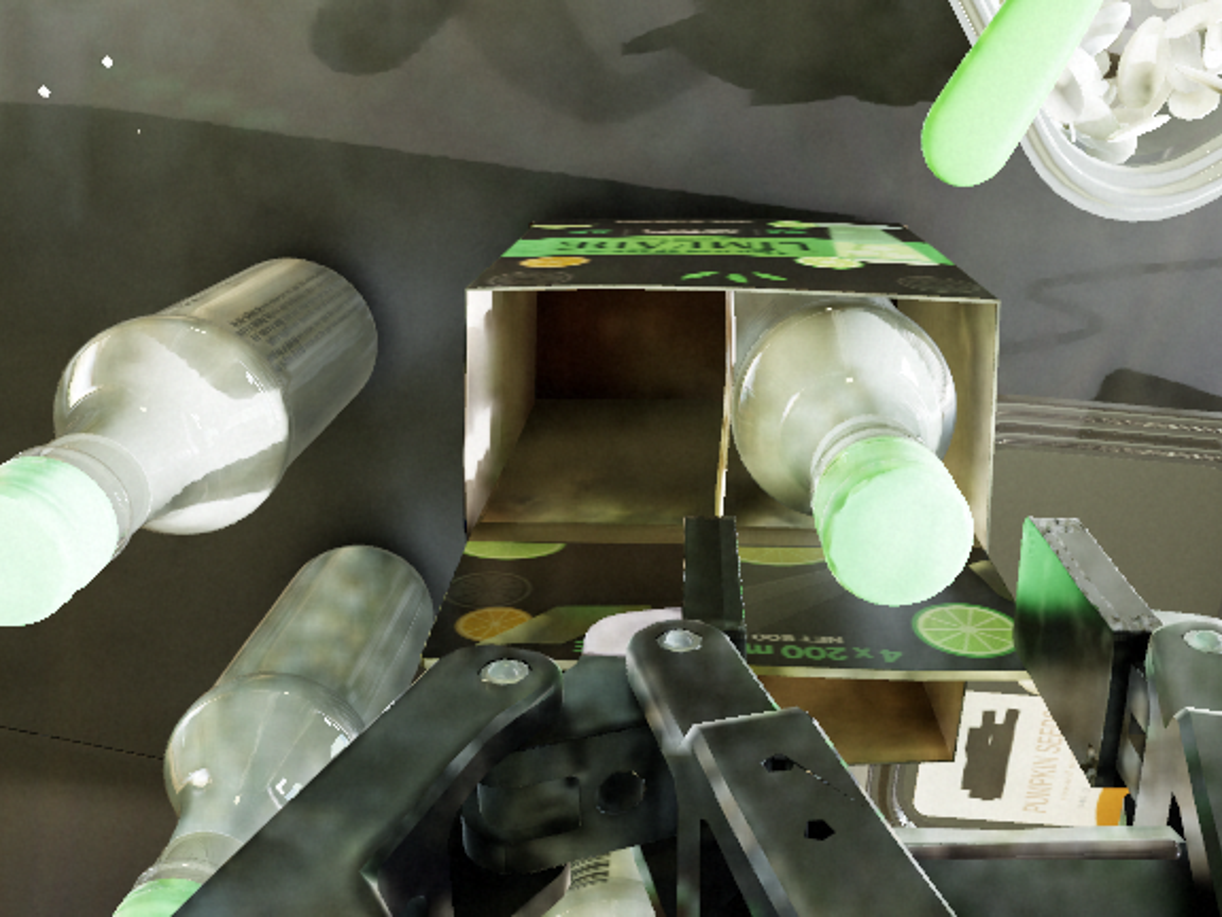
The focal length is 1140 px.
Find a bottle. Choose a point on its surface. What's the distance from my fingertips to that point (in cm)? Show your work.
Where the fingertips would meet: at (870, 569), depth ≈ 17.2 cm
Bottle: at (189, 376), depth ≈ 24.0 cm
Ahead = object depth - fingertip depth = 24.0 - 17.2 = 6.8 cm
Right of the fingertips ≈ -13.4 cm
Down from the fingertips ≈ -3.4 cm
Straight-line distance = sqrt(ahead^2 + right^2 + down^2) = sqrt(6.8^2 + (-13.4)^2 + (-3.4)^2) = 15.4 cm
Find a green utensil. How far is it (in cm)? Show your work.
Position in the image: (1027, 66)
Edges: (966, 55), (1042, 103)
Size in the image = sqrt((1042 - 966)^2 + (103 - 55)^2) = 90 px
Physical size ≈ 2.1 cm
Distance from the camera = focal length * physical size / size in the image = 1140 * 2.1 / 90 = 26.6 cm
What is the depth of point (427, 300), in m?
0.342
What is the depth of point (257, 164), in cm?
32.8
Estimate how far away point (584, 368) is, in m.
0.348
